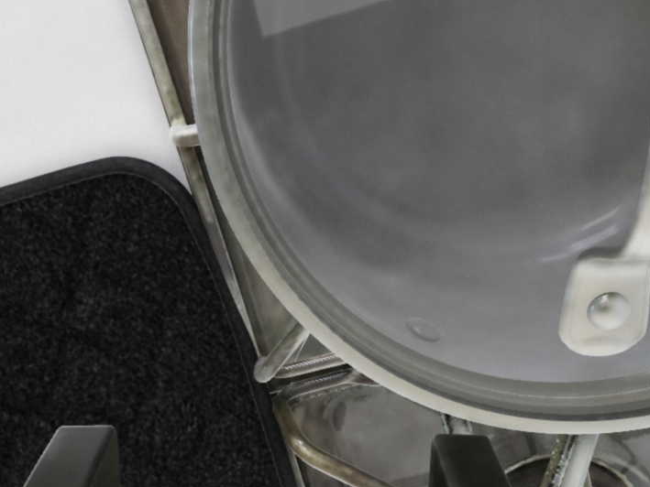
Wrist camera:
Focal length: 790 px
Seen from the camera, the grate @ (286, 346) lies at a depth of 28.0 centimetres.
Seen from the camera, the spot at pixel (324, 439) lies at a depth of 35.1 centimetres.
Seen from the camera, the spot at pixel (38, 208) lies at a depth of 29.3 centimetres.
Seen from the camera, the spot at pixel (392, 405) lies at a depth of 35.2 centimetres.
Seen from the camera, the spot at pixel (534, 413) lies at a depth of 18.3 centimetres.
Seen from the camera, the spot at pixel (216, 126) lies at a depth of 15.8 centimetres.
